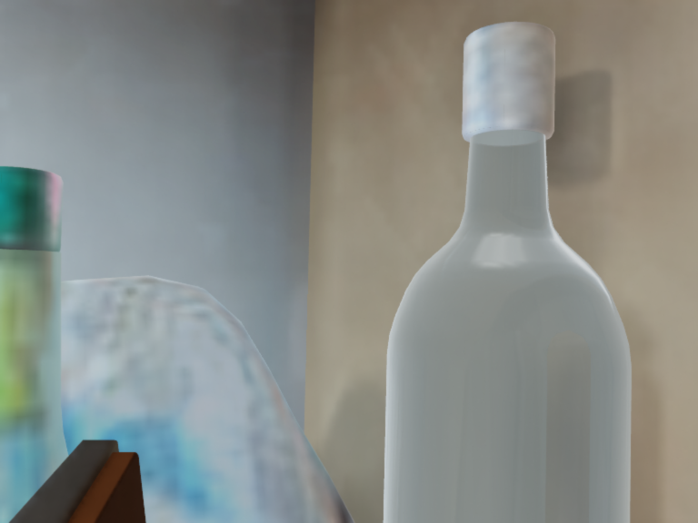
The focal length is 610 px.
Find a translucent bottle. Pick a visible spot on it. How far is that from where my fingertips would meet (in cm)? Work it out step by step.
Where the fingertips would meet: pixel (420, 460), depth ≈ 9.2 cm
Translucent bottle: pixel (533, 330), depth ≈ 19.0 cm
Forward = object depth - fingertip depth = 19.0 - 9.2 = 9.8 cm
Right of the fingertips ≈ 4.6 cm
Down from the fingertips ≈ -0.8 cm
Total distance = √(forward² + right² + down²) = √(9.8² + 4.6² + (-0.8)²) = 10.9 cm
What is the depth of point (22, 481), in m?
0.17
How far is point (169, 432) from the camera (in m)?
0.22
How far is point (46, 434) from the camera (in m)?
0.17
